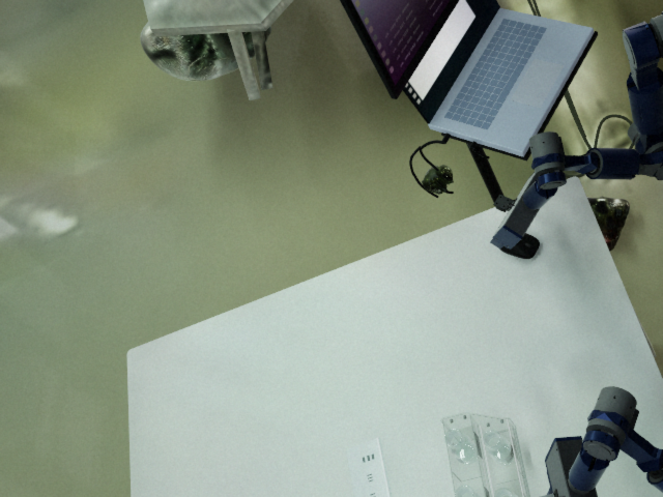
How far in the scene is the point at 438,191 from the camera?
2.253 m

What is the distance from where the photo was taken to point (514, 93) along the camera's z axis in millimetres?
2103

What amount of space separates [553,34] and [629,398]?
40.99 inches

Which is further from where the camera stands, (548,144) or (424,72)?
(424,72)

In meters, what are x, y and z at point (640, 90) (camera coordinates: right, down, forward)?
(0.555, -0.283, 1.719)

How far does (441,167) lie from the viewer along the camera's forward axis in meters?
2.239

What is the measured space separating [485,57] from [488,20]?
10.0 centimetres

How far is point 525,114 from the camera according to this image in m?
2.067

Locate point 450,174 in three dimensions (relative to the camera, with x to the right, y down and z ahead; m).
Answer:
(0.277, -0.173, 2.237)

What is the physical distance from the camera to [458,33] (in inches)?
84.65

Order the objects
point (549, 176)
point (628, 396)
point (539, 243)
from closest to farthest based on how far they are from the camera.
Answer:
point (628, 396) → point (549, 176) → point (539, 243)

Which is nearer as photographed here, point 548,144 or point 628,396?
point 628,396

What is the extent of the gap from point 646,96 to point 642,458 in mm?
678

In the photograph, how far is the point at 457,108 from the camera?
2135mm

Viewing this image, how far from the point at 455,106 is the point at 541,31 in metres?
0.263

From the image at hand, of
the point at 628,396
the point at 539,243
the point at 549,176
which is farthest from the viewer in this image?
the point at 539,243

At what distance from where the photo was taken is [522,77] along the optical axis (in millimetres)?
2118

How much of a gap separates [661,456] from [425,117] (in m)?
0.993

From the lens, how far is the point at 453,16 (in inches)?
83.80

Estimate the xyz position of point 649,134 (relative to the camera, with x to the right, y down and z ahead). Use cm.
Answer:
(60.6, -21.8, 182.8)

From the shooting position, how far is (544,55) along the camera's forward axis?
2.128 metres

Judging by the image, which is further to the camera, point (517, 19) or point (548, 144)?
point (517, 19)

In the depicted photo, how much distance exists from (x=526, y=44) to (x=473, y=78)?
5.58 inches
